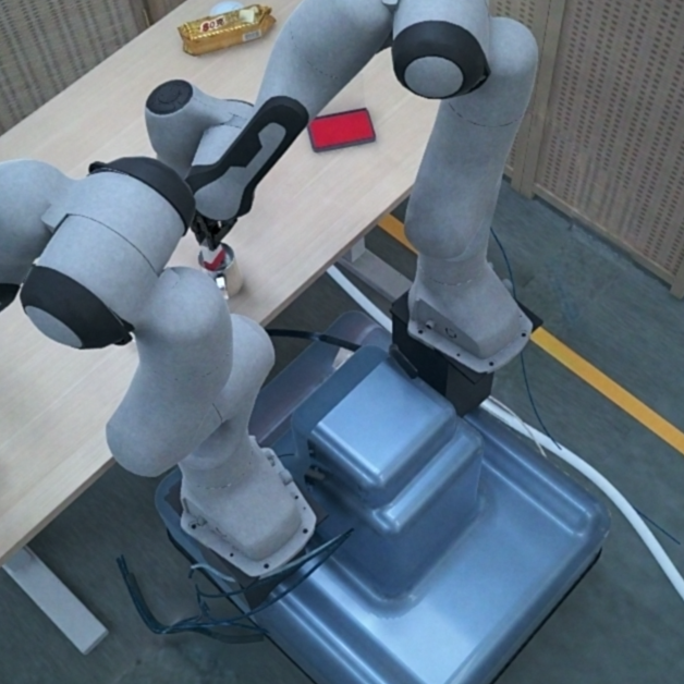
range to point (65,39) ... 2.55 m
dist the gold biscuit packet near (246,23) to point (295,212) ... 0.46 m
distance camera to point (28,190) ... 1.04 m
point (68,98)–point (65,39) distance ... 0.54 m
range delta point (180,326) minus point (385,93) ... -0.98 m
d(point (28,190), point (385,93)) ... 1.14 m
